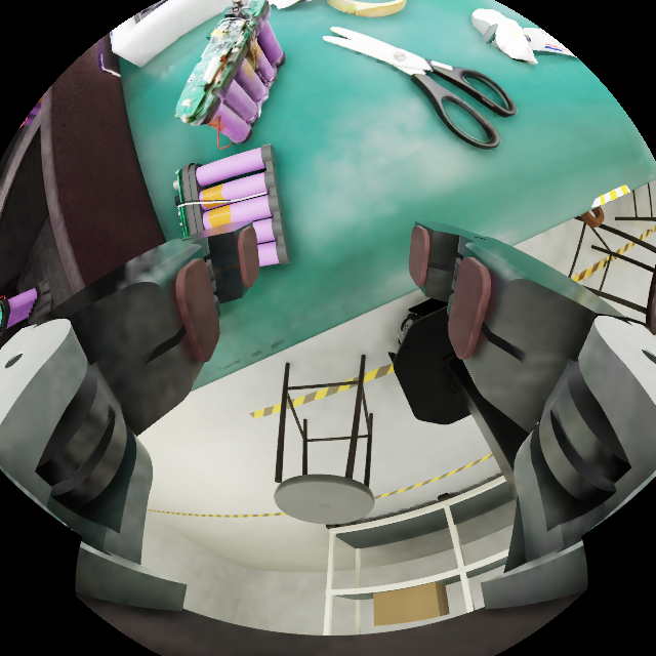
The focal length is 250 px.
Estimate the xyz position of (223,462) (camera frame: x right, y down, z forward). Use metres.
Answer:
(-0.732, 0.948, 1.508)

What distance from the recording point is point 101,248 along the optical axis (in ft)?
0.43

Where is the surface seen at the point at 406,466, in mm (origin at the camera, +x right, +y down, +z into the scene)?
(507, 898, 1418)

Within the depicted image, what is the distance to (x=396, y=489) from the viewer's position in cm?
153.2

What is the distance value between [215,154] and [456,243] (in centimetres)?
21.8

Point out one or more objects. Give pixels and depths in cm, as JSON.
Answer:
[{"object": "purple battery pack", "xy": [196, 195], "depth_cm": 17.5}, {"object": "black-handled scissors", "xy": [432, 89], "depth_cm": 13.7}]

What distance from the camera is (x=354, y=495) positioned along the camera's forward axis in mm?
600

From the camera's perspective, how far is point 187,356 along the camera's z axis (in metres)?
0.06

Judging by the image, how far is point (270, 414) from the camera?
127.9cm

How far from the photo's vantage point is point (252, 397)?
1239mm

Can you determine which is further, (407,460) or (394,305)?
(407,460)

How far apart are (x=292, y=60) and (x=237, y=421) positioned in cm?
150.0

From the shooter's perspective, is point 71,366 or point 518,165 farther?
point 518,165

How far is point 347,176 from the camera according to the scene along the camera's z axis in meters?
0.19

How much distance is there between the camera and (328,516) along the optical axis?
0.67m

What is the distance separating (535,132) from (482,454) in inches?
72.73

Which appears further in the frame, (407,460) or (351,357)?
(407,460)

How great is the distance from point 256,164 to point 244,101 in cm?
5.6
